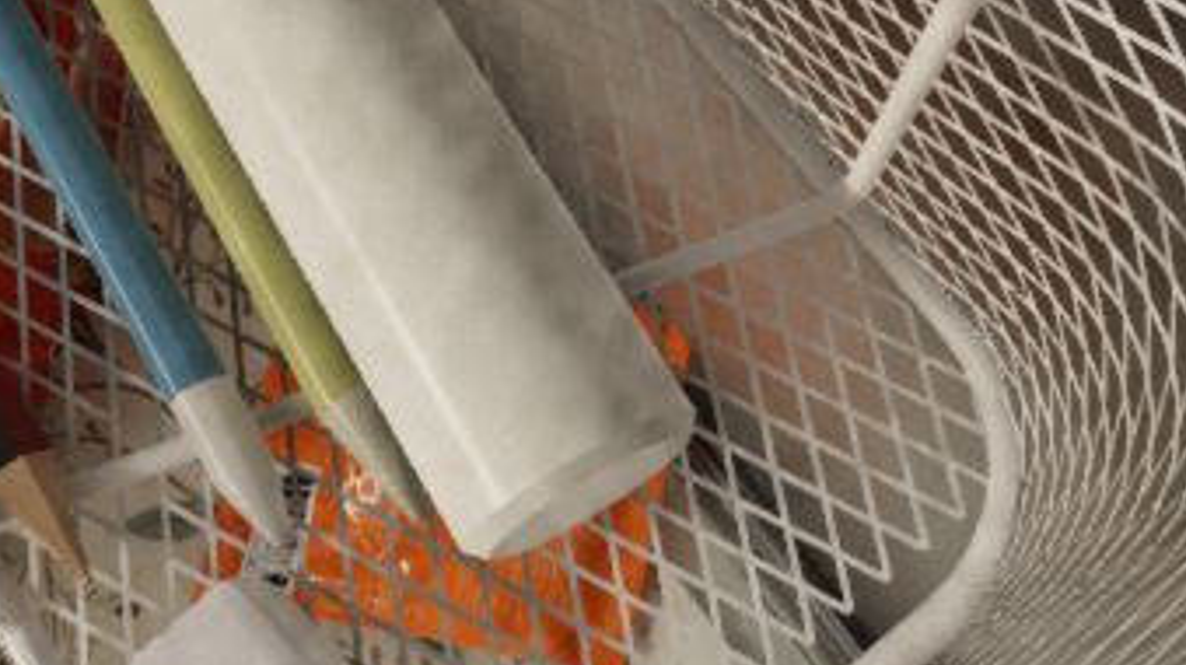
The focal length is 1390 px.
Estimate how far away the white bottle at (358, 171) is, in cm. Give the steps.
Physical size ≈ 2.5 cm
Edges: (273, 220), (493, 94)
Size in the image = sqrt((493 - 273)^2 + (220 - 94)^2) = 254 px
Depth = focal length * physical size / size in the image = 1390 * 2.5 / 254 = 13.7 cm
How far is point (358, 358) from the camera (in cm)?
13.1
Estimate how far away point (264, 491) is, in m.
0.140
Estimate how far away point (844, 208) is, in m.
0.153
